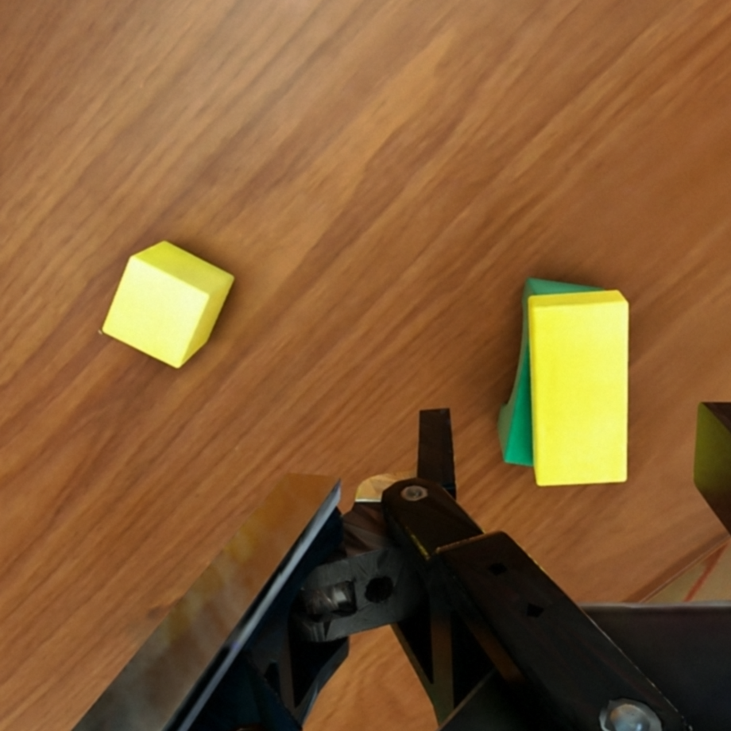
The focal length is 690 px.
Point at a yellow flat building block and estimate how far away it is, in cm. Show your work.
Pixel: (564, 336)
Edges: (577, 292), (584, 483)
Apparent size = √((584 − 577)² + (483 − 292)²) = 191 px
True size ≈ 6.2 cm
Distance from the camera = focal length × true size / apparent size = 690 × 6.2 / 191 = 22.4 cm
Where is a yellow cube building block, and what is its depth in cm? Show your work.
Pixel: (177, 311)
Edges: (143, 351), (190, 254)
Apparent size = √((190 − 143)² + (351 − 254)²) = 108 px
True size ≈ 3.9 cm
Distance from the camera = focal length × true size / apparent size = 690 × 3.9 / 108 = 24.9 cm
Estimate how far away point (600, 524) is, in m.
0.279
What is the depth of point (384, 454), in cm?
27.4
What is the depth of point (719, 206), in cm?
24.1
